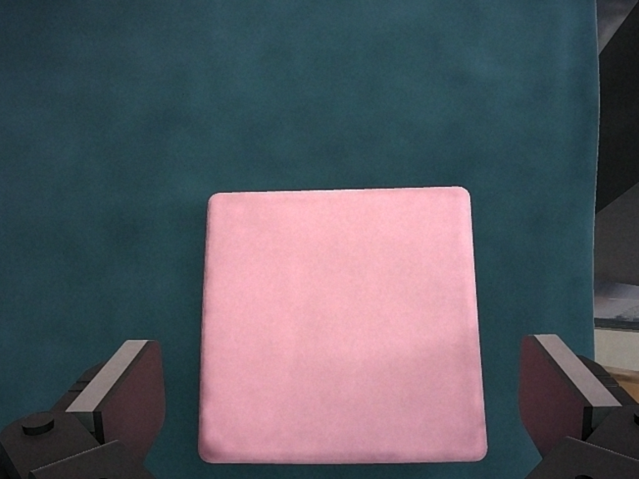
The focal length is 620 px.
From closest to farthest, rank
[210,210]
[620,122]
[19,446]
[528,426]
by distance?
[19,446]
[528,426]
[210,210]
[620,122]

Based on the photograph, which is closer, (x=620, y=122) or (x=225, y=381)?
(x=225, y=381)

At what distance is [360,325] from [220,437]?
43mm

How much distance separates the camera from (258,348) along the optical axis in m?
0.154

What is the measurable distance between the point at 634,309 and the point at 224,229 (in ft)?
2.239

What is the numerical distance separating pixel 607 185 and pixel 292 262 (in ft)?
1.137

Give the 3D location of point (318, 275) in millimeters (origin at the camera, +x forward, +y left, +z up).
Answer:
(158, 0, -9)

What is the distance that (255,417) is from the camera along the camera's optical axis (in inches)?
5.89

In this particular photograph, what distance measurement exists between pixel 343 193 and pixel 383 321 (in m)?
0.035

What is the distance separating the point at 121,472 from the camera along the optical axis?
0.082 metres

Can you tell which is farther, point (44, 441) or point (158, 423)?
point (158, 423)

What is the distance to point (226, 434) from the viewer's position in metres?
0.149

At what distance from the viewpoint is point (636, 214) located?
434 mm

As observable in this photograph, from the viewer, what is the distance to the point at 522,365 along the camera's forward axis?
0.145 meters

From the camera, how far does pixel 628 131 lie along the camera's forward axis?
41.1cm

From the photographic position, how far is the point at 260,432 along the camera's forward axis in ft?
0.488

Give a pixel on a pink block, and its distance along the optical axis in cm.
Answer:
(351, 333), 15.4 cm

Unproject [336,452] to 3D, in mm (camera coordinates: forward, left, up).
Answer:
(147, -4, -50)
